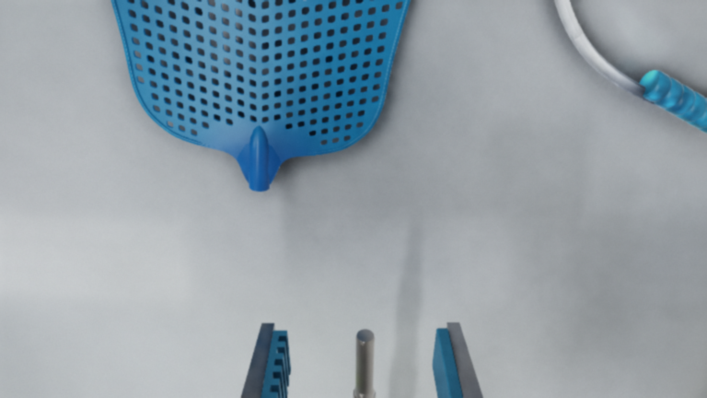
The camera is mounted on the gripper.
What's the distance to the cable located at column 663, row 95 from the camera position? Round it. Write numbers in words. Seventeen centimetres.
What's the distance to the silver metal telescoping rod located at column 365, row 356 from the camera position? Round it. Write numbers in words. Sixteen centimetres.
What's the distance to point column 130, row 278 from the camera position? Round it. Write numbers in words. Twenty-two centimetres.
